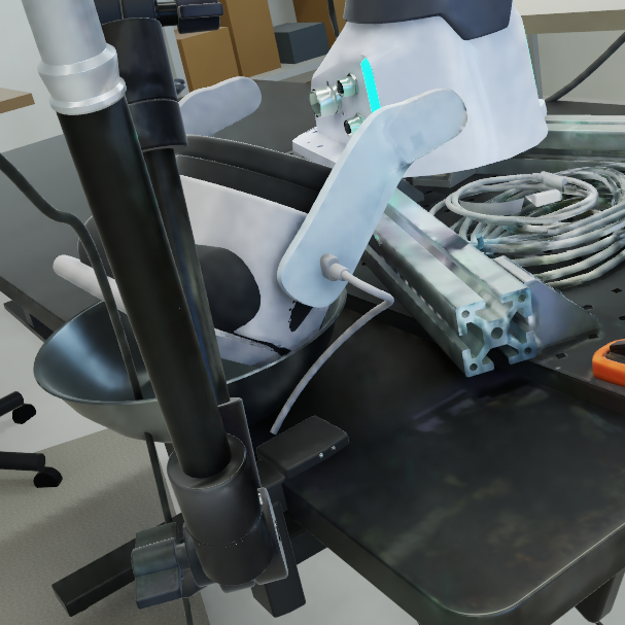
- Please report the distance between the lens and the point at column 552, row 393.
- approximately 45.5 centimeters
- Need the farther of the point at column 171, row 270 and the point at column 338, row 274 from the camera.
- the point at column 338, row 274
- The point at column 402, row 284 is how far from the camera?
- approximately 54.9 centimeters
